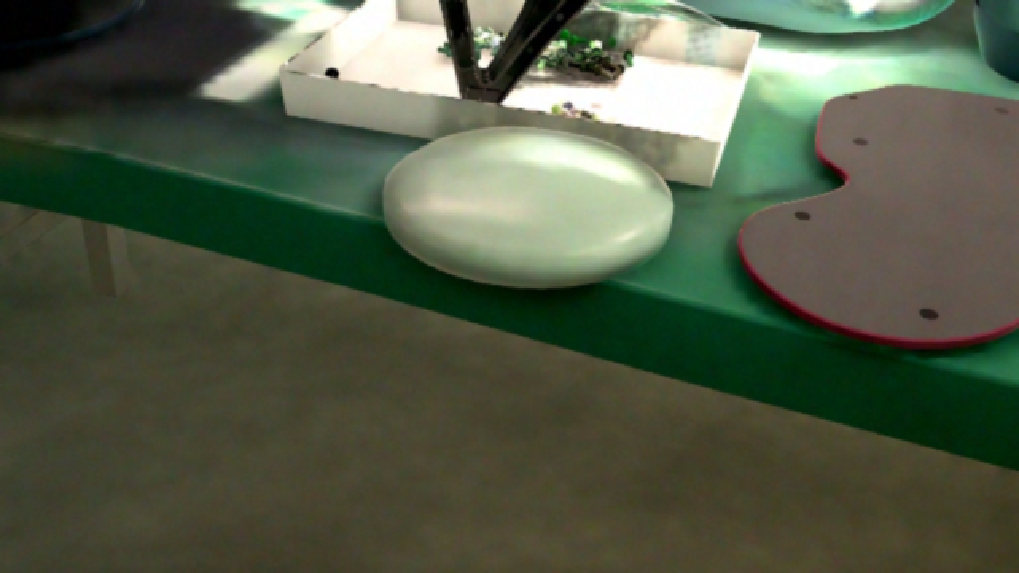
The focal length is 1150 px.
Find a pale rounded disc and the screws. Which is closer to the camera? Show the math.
Pale rounded disc: pixel (538, 217), depth ~ 34.2 cm
Screws: pixel (601, 62), depth ~ 47.3 cm
Depths: 34.2 < 47.3
Answer: pale rounded disc
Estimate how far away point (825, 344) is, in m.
0.323
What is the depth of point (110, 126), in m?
0.417
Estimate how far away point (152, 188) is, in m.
0.396
